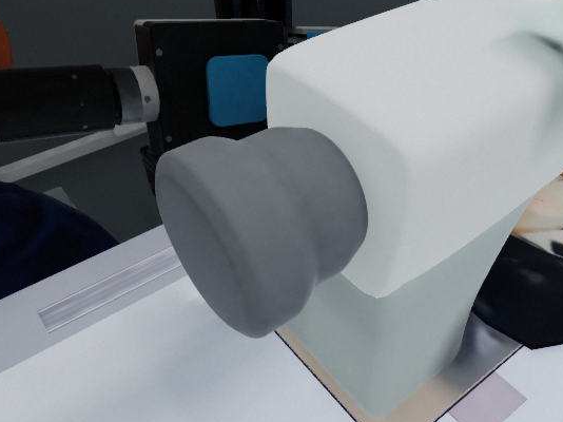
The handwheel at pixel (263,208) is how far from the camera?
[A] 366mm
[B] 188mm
[B] 188mm
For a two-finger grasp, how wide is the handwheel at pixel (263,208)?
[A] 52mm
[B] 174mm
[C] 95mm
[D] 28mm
[C] 95mm
